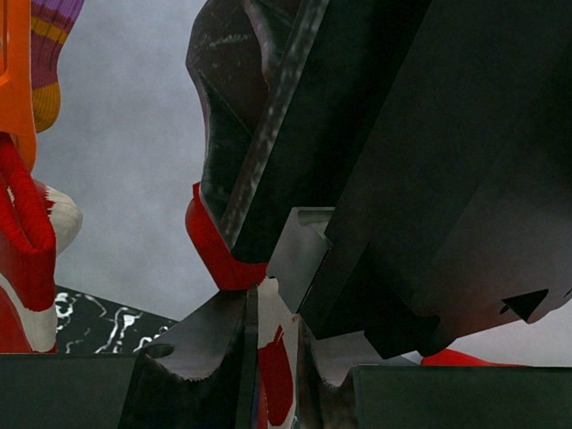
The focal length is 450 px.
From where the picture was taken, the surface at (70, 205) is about 4.2 inches away.
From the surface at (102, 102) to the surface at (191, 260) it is 8.3 inches.
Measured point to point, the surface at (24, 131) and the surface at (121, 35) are 15.6 inches apart.
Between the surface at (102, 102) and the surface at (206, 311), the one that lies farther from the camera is the surface at (102, 102).
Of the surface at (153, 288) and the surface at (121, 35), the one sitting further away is the surface at (153, 288).
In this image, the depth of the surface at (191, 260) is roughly 22.2 inches.
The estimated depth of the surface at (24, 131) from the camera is 4.0 inches.
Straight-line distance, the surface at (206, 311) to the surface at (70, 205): 1.7 inches.
